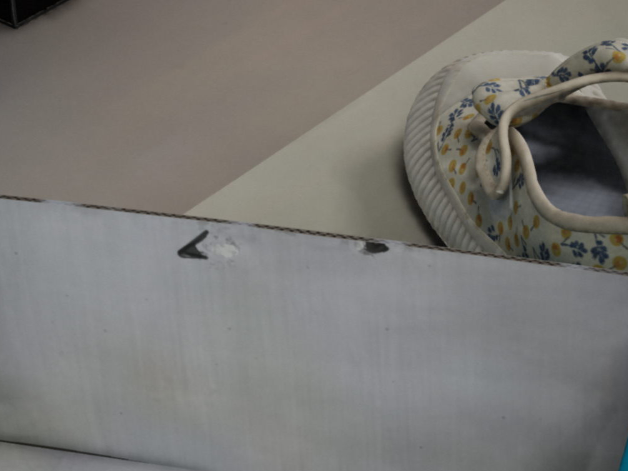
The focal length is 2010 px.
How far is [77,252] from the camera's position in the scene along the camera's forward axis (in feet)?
1.97

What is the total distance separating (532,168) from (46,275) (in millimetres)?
163

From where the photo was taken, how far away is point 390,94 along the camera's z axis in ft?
2.70

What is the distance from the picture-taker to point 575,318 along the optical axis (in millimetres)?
559

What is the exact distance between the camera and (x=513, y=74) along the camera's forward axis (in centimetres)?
74.6

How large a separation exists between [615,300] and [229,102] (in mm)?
310

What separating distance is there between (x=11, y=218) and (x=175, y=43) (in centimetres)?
28.5

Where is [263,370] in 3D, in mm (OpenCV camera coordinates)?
(-15, 41, 606)

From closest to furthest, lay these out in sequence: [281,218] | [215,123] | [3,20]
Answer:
[281,218] < [215,123] < [3,20]

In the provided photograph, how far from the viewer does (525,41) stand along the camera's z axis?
0.85 meters

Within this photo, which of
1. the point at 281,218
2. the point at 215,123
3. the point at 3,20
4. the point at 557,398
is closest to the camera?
the point at 557,398

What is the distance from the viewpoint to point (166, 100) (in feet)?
2.73

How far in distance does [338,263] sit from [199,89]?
0.28 m

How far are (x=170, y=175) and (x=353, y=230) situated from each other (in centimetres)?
8.5

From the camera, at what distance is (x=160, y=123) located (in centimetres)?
81.9

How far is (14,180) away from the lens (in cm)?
79.1

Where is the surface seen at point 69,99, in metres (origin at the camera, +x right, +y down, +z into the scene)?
(-0.102, -0.057, 0.840)

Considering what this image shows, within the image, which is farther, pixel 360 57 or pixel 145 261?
pixel 360 57

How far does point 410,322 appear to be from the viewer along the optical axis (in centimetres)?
57.9

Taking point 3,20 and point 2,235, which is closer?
point 2,235

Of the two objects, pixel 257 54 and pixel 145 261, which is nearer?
pixel 145 261

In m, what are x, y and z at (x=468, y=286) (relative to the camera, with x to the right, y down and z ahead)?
(0.043, 0.014, 0.565)

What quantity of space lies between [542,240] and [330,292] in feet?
0.31
